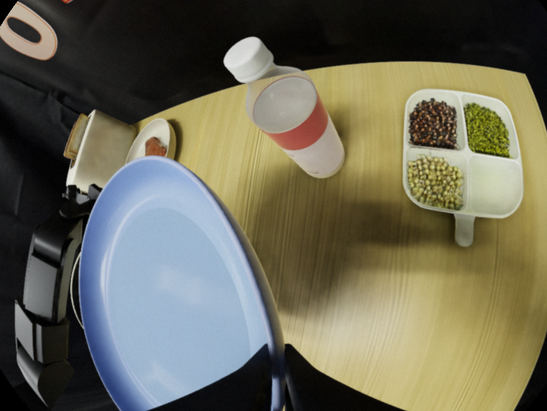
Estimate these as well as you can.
**How far off is the white divided tray @ (496,180) from whoever took this picture?
(A) 0.113 m
(B) 0.178 m**
B

**Between the bottle @ (282,108) and the point at (205,361), which is further from where the shot was taken?
(A) the bottle @ (282,108)
(B) the point at (205,361)**
A

**Please estimate how far the white divided tray @ (496,180) lies from the bottle @ (282,108).
(A) 0.273 m
(B) 0.504 m**
A

